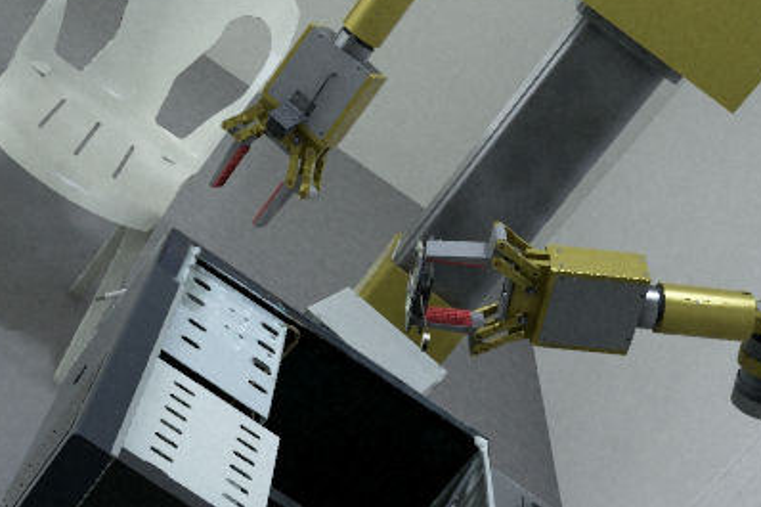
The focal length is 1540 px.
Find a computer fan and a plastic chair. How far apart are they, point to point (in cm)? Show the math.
Computer fan: at (412, 291), depth ≈ 143.1 cm
Plastic chair: at (169, 35), depth ≈ 304.9 cm
Gap across the image ≈ 58.2 cm
Depth gap = 304.9 - 143.1 = 161.8 cm
Straight-line distance = √(gap across the image² + depth gap²) = √(58.2² + 161.8²) = 171.9 cm
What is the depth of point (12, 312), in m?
3.012
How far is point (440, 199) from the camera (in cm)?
194.7
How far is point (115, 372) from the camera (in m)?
1.087
